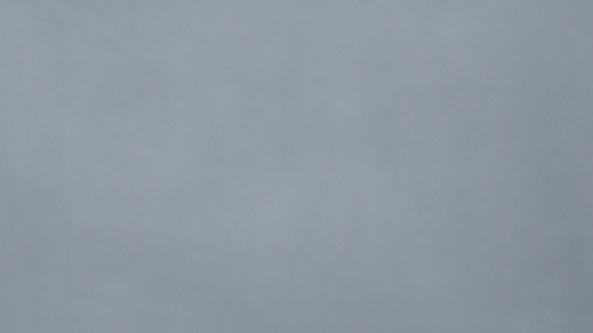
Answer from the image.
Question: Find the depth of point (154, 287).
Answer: 30.8 cm

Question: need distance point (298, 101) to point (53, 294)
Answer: 8.7 cm

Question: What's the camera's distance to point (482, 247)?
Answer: 30.3 cm

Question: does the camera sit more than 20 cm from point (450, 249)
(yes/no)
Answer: yes

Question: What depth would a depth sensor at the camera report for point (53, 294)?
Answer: 30.9 cm

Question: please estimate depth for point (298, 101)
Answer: 28.5 cm

